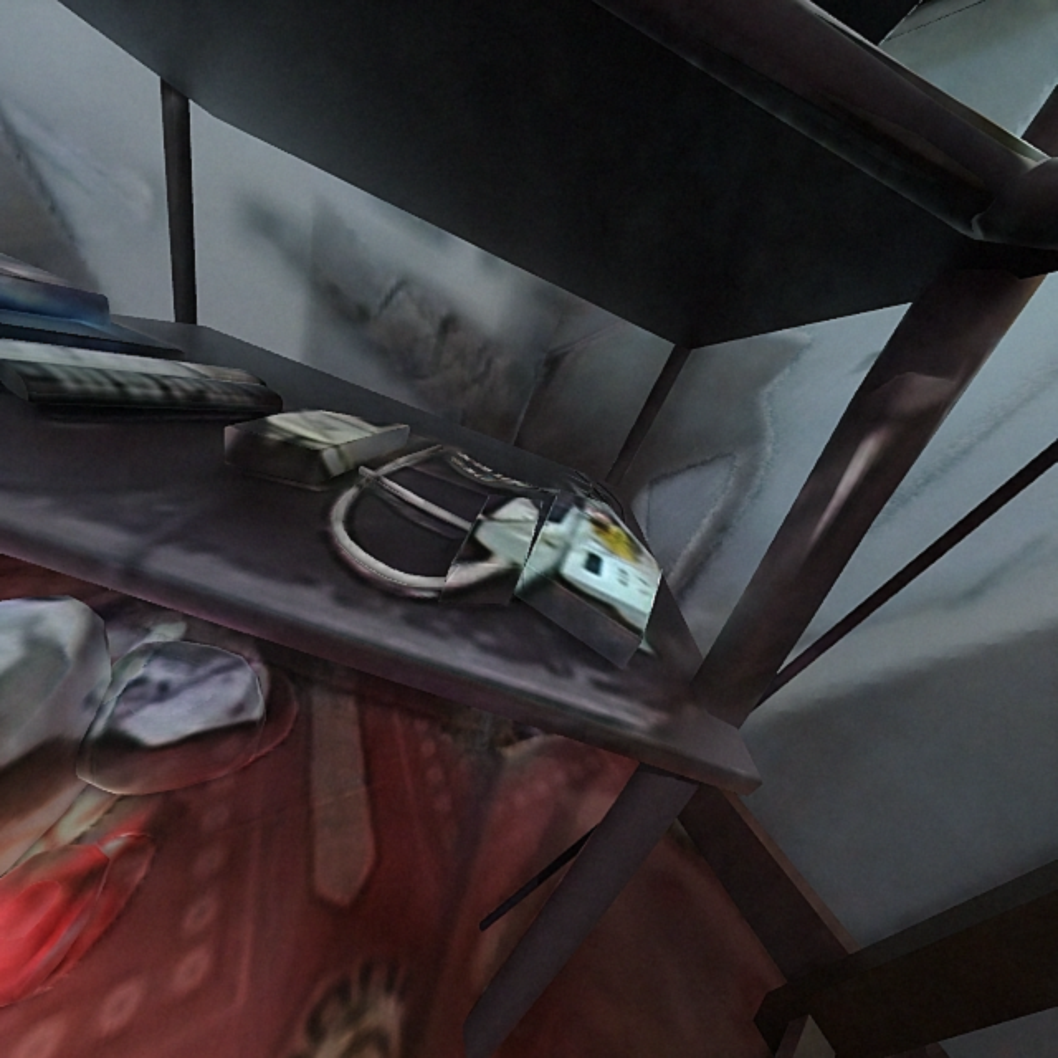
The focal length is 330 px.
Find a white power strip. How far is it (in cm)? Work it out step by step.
Pixel: (566, 566)
Opposite edges: (539, 534), (649, 611)
Size in pixels = √((649 - 539)² + (611 - 534)²) = 134 px
Real size ≈ 9.0 cm
Distance from the camera = focal length × real size / size in pixels = 330 × 9.0 / 134 = 22.2 cm
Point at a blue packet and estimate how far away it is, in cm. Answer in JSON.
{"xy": [27, 296], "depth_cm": 24.7}
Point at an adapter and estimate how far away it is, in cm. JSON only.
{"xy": [321, 438], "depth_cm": 23.6}
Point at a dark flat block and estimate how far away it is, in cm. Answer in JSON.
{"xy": [104, 387], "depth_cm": 21.1}
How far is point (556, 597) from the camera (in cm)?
19.4
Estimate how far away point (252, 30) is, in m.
0.200
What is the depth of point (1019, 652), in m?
0.319
